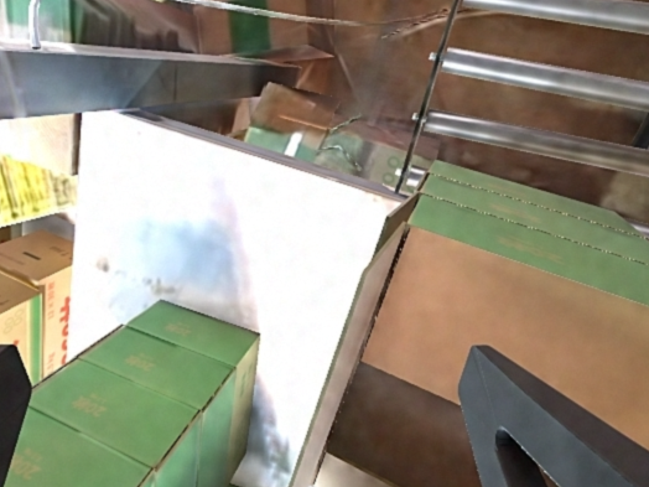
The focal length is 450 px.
[INFO] range to the green cardboard box at 72,461 (m): 0.438
[INFO] end effector aim correction toward the green cardboard box at 72,461 (m; positive means left and down): 0.179, 0.352
[INFO] lateral correction for the point at 571,211: right
[INFO] TCP correction for the point at 634,409 (m; use signs: + is left and down): -0.196, 0.130
